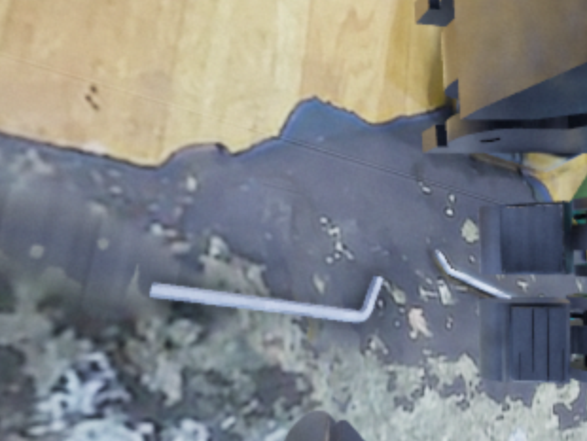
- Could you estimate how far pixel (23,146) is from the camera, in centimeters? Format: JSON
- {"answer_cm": 15.1}
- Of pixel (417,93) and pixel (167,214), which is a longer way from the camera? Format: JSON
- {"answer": "pixel (417,93)"}
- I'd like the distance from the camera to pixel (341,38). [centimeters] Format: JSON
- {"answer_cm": 19.8}
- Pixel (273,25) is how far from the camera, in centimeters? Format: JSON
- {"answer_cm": 18.9}
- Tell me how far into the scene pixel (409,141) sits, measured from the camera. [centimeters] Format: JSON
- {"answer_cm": 19.9}
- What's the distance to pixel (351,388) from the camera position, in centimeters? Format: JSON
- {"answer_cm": 16.5}
